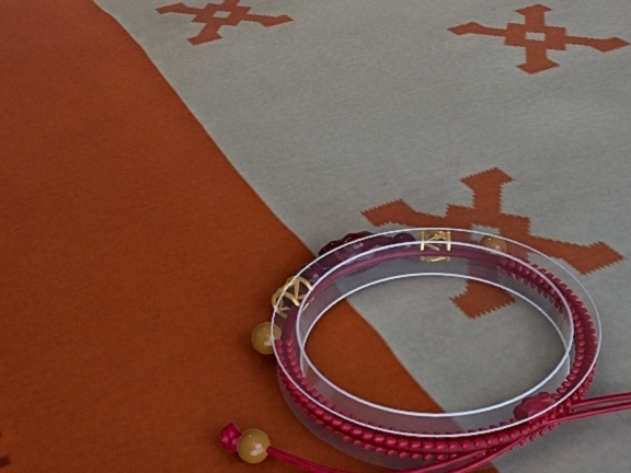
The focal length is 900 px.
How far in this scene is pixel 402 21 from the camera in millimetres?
321

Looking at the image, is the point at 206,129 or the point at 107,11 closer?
the point at 206,129

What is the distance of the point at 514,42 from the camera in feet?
0.973

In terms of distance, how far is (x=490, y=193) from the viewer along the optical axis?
0.219m

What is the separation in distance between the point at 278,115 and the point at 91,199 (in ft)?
0.208

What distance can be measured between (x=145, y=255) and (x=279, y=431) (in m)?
0.067

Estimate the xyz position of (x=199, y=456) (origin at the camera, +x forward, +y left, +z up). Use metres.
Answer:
(0.155, 0.020, -0.038)

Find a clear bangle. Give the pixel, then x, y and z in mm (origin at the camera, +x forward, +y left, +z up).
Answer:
[402, 256], at (190, -18, -4)

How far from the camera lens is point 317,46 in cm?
30.7

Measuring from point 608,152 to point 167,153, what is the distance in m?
0.118

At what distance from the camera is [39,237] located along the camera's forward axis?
21.9 centimetres

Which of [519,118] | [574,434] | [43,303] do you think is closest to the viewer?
[574,434]

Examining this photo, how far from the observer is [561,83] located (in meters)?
0.267

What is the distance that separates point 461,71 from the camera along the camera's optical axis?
0.920ft

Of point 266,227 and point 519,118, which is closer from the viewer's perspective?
point 266,227

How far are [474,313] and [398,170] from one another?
0.201 feet

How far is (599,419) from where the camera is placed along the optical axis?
6.10 inches

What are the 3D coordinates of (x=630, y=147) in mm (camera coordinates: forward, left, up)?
(233, -81, 23)
